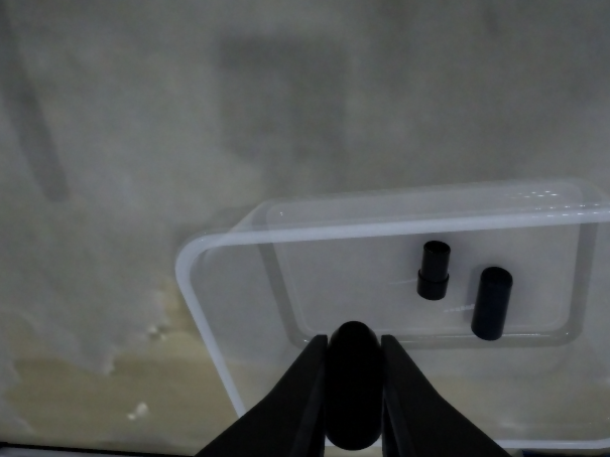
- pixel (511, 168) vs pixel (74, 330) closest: Pixel (511, 168)
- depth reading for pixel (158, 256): 229 millimetres
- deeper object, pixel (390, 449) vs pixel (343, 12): Pixel (343, 12)
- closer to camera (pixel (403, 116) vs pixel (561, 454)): Pixel (403, 116)
